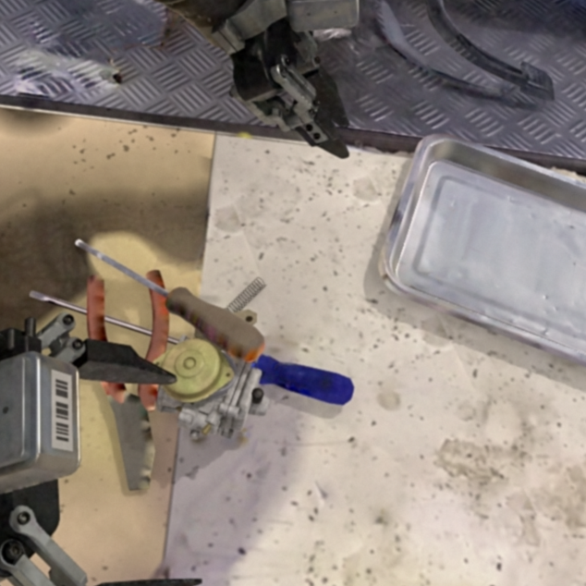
Give me the depth of the blue handled screwdriver at pixel (326, 391). In mm, please. Leave out the unit.
658
ok so the spot at (556, 174) and the round brass-colored component at pixel (196, 370), which one is further away from the camera in this shot
spot at (556, 174)
Who's farther from the camera here, the brown handled screwdriver at pixel (202, 314) or the spot at (552, 334)?
spot at (552, 334)
At what distance from the camera does the spot at (430, 139) appear (mm)? Leave out the unit.
808
What depth would a depth sensor at the camera report for the red handled pliers at pixel (129, 411) (mm)? Leave out the unit.
638
Find the real distance, not the image one, between the blue handled screwdriver at pixel (326, 391) and the red handled pliers at pixel (129, 411). In mm, please. Leave out the unit.
163
